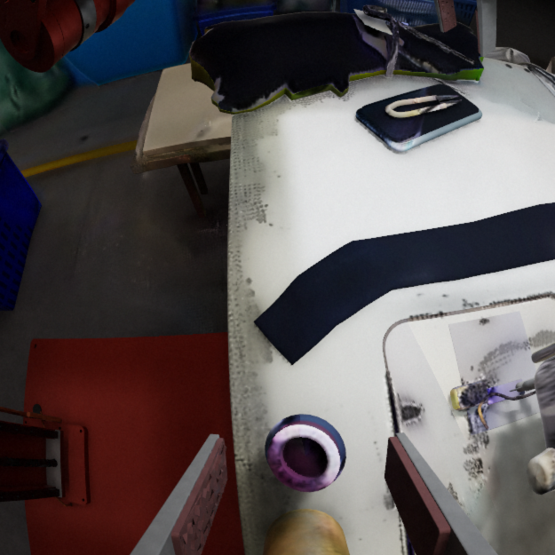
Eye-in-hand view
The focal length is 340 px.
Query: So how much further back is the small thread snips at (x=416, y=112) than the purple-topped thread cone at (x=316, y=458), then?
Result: ~19.1 cm
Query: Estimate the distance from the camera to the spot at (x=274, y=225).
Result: ~26.6 cm
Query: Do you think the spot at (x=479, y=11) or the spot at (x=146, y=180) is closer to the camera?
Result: The spot at (x=479, y=11)
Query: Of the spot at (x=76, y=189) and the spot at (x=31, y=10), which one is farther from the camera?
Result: The spot at (x=76, y=189)
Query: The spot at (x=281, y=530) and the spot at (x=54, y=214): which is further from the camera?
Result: The spot at (x=54, y=214)
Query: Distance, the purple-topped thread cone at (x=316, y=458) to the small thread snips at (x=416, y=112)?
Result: ~33.0 cm
